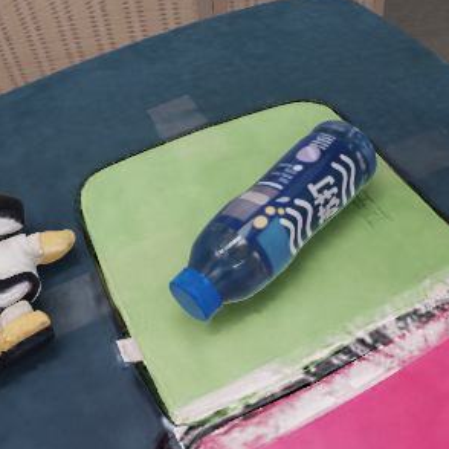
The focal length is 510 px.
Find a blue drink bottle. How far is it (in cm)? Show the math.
Pixel: (295, 206)
Edges: (256, 181), (311, 236)
Size in pixels = sqrt((311 - 256)^2 + (236 - 181)^2) = 78 px
Actual size: about 6.0 cm
Distance = focal length * actual size / size in pixels = 510 * 6.0 / 78 = 39.2 cm
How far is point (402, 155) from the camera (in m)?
0.506
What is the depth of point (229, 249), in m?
0.353
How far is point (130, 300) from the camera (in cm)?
40.4
